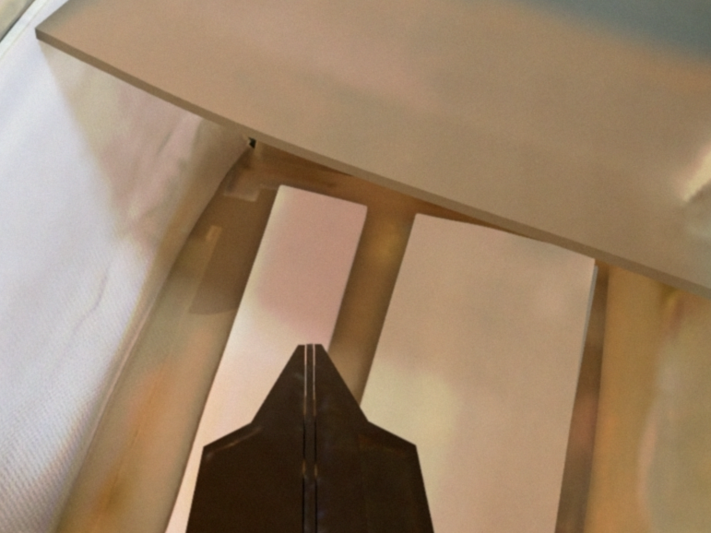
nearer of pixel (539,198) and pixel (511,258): pixel (539,198)
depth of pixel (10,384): 26.6 centimeters
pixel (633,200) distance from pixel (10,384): 23.4 centimeters
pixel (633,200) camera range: 20.0 centimeters
